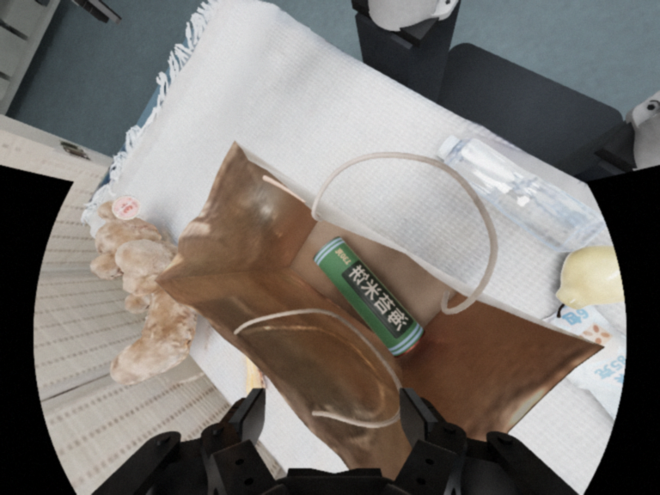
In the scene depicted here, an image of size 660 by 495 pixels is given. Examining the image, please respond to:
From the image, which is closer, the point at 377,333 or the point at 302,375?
the point at 302,375

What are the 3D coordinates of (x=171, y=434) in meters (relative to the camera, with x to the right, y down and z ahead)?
(-0.063, 0.075, 0.093)

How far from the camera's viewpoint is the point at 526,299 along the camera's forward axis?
0.363 metres

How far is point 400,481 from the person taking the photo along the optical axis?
0.215 feet

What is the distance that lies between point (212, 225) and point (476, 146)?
372 millimetres

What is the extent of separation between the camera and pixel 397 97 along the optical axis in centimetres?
43.4

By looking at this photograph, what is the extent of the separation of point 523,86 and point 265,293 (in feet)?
3.880

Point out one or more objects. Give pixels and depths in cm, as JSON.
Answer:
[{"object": "green can", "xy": [384, 308], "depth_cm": 35.9}, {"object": "lumpy brown toy", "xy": [149, 354], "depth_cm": 38.2}, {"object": "clear water bottle", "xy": [473, 158], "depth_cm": 34.4}]

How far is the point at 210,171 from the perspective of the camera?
548 mm

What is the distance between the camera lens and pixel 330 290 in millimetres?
449

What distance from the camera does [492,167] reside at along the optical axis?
336 mm

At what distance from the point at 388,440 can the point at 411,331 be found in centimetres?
17.5

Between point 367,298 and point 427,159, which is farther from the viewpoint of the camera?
point 367,298

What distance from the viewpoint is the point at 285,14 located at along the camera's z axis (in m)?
0.512

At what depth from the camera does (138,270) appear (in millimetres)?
398

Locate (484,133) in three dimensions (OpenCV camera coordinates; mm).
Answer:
(258, -190, 390)

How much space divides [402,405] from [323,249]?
275 millimetres

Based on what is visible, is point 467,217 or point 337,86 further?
point 337,86
